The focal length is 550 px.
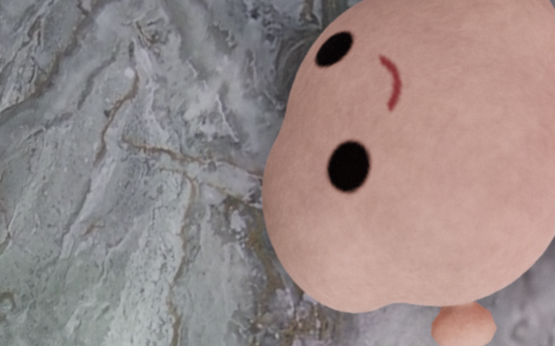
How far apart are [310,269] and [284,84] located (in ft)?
0.346

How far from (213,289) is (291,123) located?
0.334 feet

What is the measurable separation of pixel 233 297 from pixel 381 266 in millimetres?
100

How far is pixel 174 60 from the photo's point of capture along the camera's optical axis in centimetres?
24.5

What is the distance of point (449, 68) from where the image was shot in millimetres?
131

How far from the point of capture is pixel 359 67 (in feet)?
0.458

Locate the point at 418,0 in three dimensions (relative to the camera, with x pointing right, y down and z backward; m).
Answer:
(0.037, -0.046, -0.144)

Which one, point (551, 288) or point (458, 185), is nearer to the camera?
point (458, 185)

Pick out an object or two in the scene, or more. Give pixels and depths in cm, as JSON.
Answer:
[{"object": "doll", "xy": [399, 140], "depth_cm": 13.1}]

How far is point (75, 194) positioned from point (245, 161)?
8.2cm

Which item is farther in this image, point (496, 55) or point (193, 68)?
point (193, 68)

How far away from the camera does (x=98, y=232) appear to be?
0.246 metres

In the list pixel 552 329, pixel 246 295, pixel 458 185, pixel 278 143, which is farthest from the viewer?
pixel 246 295

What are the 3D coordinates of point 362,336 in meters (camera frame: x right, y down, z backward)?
(0.034, 0.064, -0.217)

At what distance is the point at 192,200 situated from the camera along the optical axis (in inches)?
9.34

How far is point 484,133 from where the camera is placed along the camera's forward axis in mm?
129

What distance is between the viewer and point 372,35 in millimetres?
142

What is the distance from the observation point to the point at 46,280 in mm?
249
